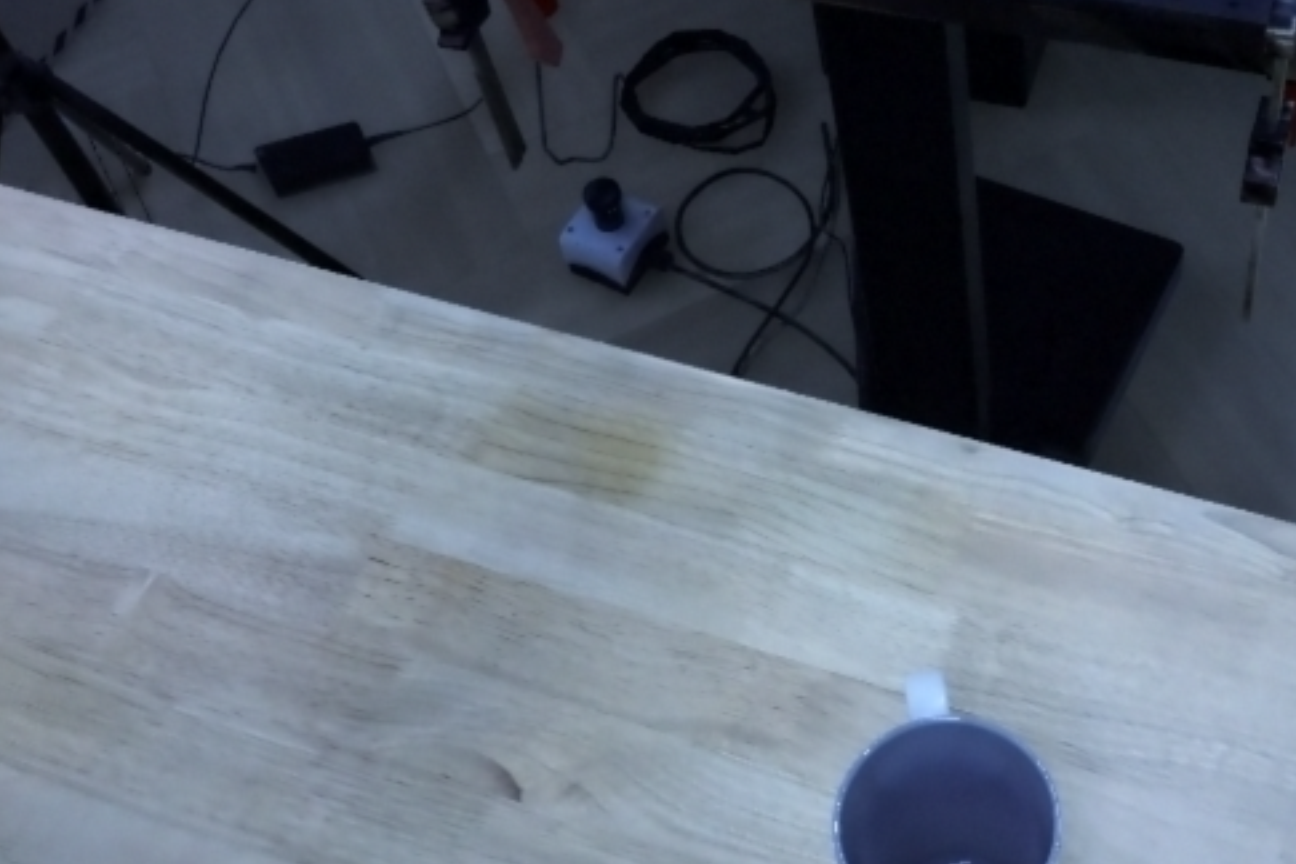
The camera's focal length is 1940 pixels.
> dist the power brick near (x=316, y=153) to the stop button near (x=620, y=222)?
0.36 m
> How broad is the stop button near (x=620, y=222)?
0.10 m
